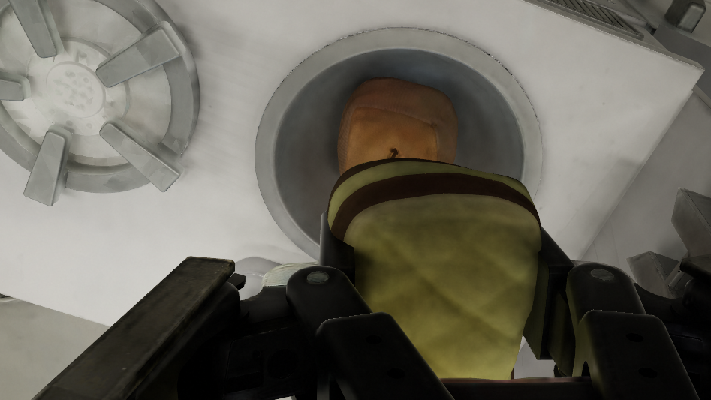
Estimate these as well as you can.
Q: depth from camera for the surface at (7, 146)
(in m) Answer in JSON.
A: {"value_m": 0.387}
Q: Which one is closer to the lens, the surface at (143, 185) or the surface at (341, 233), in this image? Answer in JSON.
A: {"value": "surface at (341, 233)"}
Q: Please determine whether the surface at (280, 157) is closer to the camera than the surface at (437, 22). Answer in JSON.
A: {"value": false}
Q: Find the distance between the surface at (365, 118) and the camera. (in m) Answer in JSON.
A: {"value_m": 0.390}
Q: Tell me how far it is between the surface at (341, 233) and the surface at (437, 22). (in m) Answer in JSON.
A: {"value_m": 0.227}
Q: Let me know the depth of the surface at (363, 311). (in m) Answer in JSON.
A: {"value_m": 0.115}
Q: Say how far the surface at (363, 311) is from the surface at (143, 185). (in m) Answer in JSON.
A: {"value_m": 0.309}
